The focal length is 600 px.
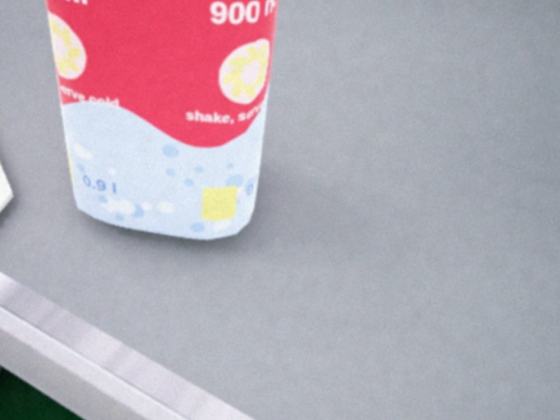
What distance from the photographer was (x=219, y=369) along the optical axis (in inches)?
9.03

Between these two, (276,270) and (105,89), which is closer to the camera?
(105,89)

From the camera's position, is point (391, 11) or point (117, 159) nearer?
point (117, 159)

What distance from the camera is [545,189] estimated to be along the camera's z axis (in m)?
0.333

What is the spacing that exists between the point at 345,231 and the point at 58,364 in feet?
0.468

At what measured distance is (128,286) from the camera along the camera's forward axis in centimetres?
25.3

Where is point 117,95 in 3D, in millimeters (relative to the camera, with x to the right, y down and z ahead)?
(-60, -42, 221)

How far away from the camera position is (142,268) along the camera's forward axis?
0.856 feet

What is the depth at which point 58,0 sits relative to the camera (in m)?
0.202

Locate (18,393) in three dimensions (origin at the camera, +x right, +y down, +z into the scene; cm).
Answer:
(-33.8, 23.6, 75.5)

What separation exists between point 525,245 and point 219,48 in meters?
0.183

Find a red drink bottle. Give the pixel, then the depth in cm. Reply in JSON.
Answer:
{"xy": [184, 162], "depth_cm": 23.8}

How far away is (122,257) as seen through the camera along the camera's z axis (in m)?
0.264

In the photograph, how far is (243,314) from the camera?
250mm

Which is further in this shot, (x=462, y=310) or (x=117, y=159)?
(x=462, y=310)

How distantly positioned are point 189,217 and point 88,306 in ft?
0.183

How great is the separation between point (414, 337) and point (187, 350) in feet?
0.305

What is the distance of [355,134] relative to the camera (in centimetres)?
35.2
